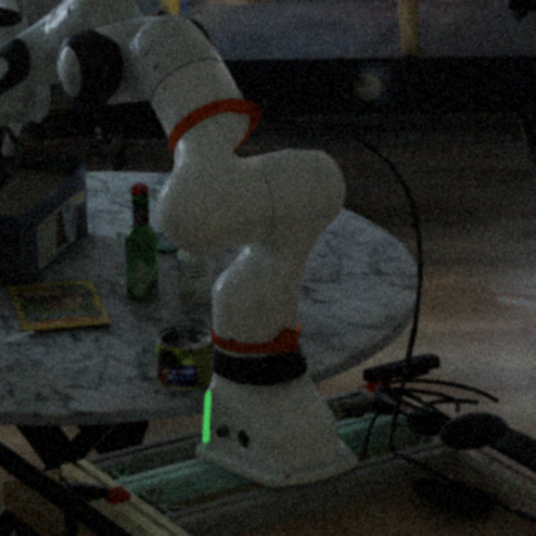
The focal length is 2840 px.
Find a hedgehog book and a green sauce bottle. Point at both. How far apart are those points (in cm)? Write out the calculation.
Hedgehog book: pixel (76, 314), depth ≈ 422.3 cm
Green sauce bottle: pixel (136, 279), depth ≈ 427.5 cm
Offset in the image plane ≈ 10.4 cm
Depth offset = 427.5 − 422.3 = 5.2 cm
Total distance = √(offset in the image plane² + depth offset²) = √(10.4² + 5.2²) = 11.6 cm
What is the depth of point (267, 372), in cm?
363.4
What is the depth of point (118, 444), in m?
4.451
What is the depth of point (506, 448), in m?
3.793
